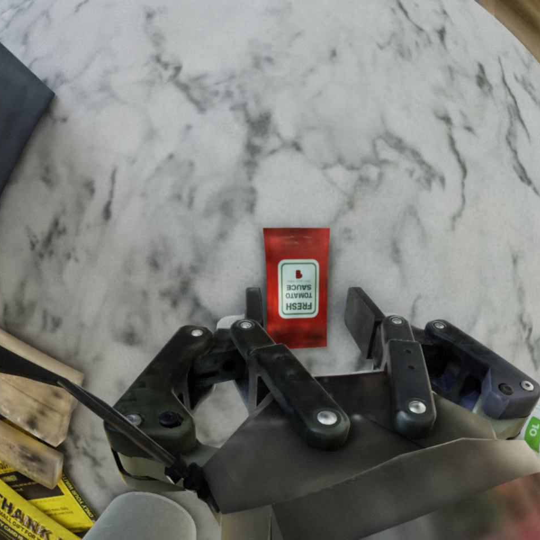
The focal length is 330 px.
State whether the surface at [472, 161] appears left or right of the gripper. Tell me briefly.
Right!
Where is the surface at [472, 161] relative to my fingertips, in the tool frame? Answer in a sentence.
Move the gripper 0.120 m to the right, 0.084 m up and 0.030 m forward.
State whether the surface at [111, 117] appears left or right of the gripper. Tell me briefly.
Left!
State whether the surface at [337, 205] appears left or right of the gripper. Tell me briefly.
Right!
